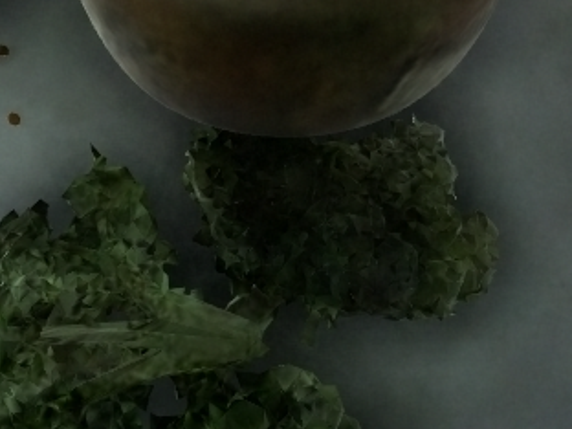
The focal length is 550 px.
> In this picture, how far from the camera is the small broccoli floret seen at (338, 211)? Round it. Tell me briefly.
The depth is 3 inches.
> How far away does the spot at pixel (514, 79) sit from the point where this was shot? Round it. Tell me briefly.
I'd say 4 inches.
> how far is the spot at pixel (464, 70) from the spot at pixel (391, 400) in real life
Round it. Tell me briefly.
Close to 2 inches.
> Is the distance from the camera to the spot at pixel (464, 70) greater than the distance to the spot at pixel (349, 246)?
yes
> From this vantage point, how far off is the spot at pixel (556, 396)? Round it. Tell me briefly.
It's roughly 4 inches from the lens.
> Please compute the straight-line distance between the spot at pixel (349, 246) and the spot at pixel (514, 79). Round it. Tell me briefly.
Somewhere around 2 inches.
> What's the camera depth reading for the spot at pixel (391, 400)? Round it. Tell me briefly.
Close to 4 inches.
